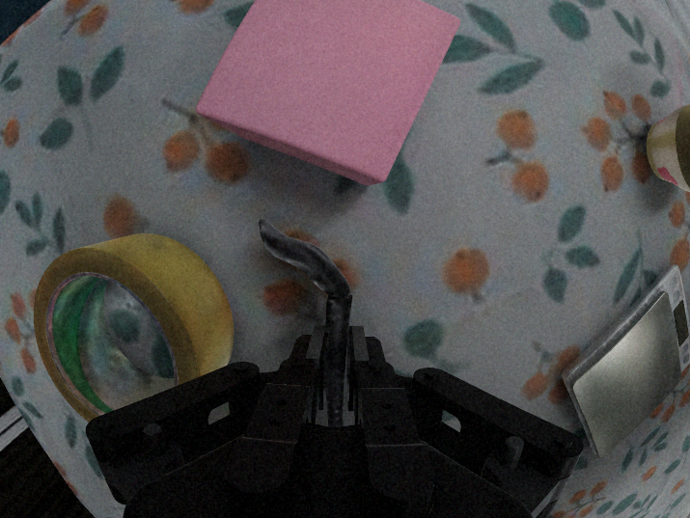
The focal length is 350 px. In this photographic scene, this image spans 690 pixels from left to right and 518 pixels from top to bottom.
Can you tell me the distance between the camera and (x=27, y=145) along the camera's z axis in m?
0.161

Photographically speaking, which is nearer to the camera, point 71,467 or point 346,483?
point 346,483

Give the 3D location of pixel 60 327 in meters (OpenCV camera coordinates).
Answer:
(-0.149, 0.036, 0.139)

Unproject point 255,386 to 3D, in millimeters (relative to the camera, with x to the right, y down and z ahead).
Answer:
(-28, 40, 104)

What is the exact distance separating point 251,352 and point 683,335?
1.048ft

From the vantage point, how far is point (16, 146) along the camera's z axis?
160mm

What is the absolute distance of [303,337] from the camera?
0.148 m

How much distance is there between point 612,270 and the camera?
0.590ft

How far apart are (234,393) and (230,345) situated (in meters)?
0.086

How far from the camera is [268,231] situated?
0.133 metres

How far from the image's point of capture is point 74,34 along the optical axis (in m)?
0.148

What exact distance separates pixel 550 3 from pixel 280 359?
270 millimetres

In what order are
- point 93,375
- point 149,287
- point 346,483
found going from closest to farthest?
1. point 346,483
2. point 149,287
3. point 93,375

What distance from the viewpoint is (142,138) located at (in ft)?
0.537

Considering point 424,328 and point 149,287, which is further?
point 424,328

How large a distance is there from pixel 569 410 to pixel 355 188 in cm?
21.3

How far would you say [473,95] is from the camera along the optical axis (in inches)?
6.36
